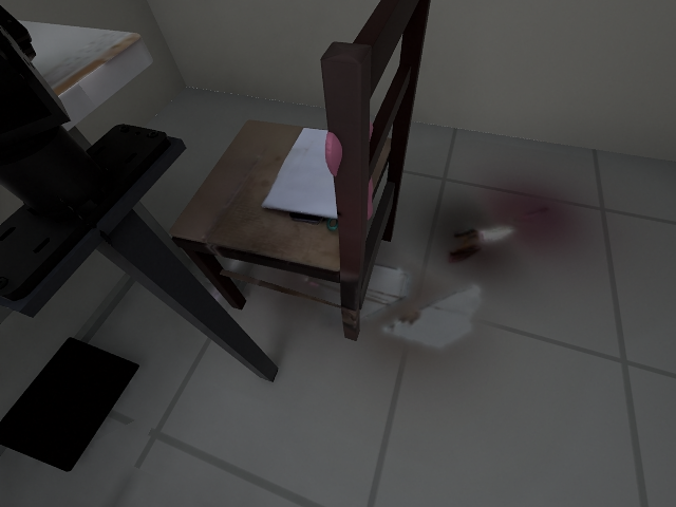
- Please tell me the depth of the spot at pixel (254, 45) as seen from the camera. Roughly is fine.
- approx. 151 cm
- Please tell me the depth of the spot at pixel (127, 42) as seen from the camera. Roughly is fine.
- approx. 48 cm
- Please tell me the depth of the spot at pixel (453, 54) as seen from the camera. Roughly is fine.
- approx. 126 cm
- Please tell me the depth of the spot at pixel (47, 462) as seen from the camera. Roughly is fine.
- approx. 79 cm
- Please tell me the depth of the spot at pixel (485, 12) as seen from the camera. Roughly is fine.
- approx. 112 cm
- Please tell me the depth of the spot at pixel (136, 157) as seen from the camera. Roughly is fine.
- approx. 31 cm
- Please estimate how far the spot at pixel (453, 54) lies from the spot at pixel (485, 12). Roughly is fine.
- approx. 17 cm
